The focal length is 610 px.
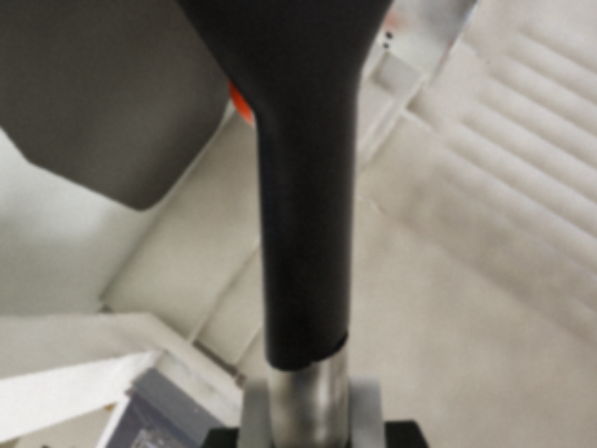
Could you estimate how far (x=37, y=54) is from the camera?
0.128 m

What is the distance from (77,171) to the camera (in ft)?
0.556

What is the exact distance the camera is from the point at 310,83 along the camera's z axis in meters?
0.058

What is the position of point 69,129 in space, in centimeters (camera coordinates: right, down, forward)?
(-5.7, -2.5, 15.5)

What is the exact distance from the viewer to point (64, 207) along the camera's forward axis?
0.176 meters

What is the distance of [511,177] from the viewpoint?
0.227 metres

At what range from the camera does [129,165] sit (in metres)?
0.191

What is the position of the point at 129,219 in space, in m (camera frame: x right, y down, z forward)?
(-0.057, -0.004, 0.215)

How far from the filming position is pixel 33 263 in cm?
18.1

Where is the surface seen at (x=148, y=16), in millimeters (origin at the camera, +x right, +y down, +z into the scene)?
(-38, -54, 151)

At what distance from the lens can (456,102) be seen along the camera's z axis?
0.232 metres

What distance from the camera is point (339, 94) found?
0.062 metres
